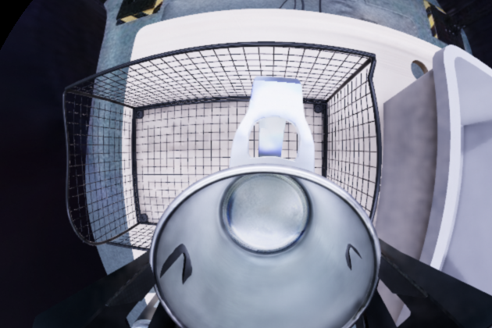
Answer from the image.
To center on the black wire mesh basket near <140, 114>, the arm must translate left.
The forward offset of the black wire mesh basket near <140, 114> from the gripper's fingertips along the tool axis is 250 millimetres.
